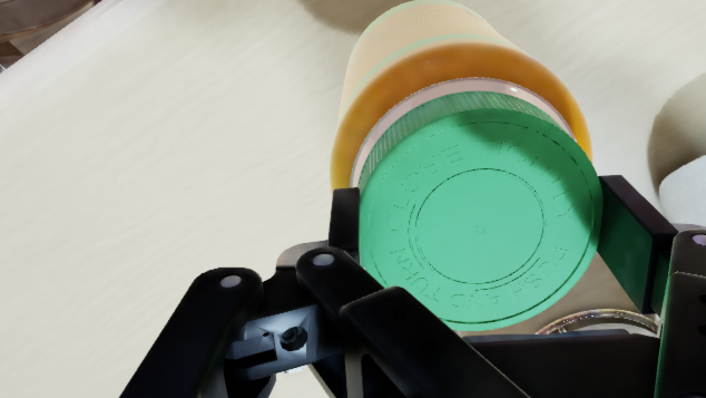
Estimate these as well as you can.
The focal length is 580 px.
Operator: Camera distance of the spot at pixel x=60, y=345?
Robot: 53.3 cm, roughly.
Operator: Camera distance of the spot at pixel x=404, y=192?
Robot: 15.7 cm, roughly.
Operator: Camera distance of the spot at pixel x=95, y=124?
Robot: 44.1 cm, roughly.
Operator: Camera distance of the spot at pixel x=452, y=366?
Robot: 8.5 cm, roughly.
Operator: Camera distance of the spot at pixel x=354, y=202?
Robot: 15.3 cm, roughly.
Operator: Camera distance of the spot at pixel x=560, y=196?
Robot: 15.6 cm, roughly.
